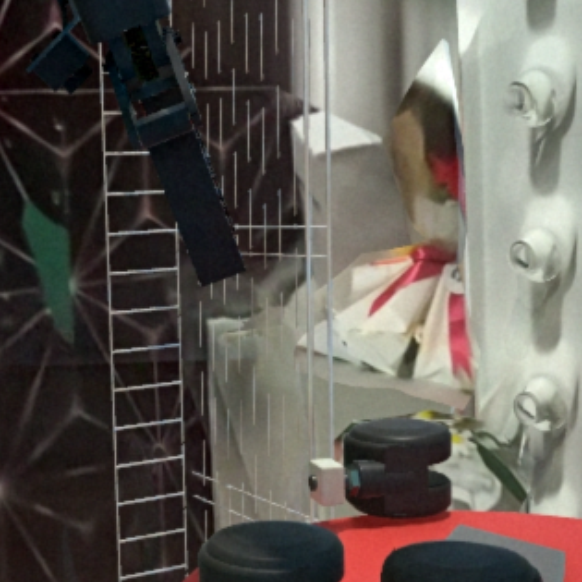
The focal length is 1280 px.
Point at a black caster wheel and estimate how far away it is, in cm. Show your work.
Pixel: (403, 475)
Edges: (308, 468), (428, 468)
Span in pixels = 428 - 308 = 120 px
Physical span ≈ 5.7 cm
Depth = focal length × physical span / span in pixels = 1280 × 5.7 / 120 = 60.8 cm
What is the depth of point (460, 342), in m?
1.619
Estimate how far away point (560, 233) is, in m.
1.492
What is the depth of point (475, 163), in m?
1.588
